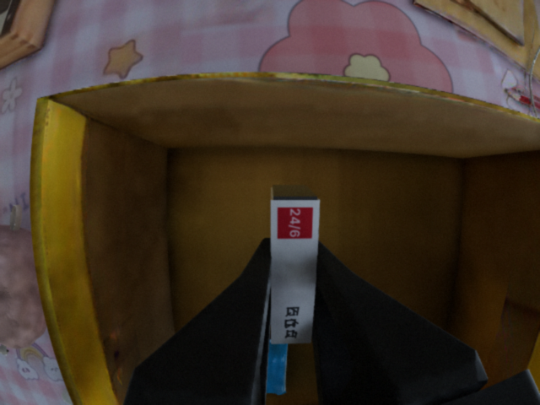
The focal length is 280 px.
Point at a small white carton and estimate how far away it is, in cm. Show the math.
Location: (299, 256)
Endpoints: (271, 264), (316, 264)
Span in the image = 316 - 271 = 45 px
True span ≈ 1.4 cm
Distance = focal length · true span / span in the image = 280 · 1.4 / 45 = 8.7 cm
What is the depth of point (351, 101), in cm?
7.8
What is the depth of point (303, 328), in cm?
9.0
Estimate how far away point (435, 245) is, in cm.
18.0
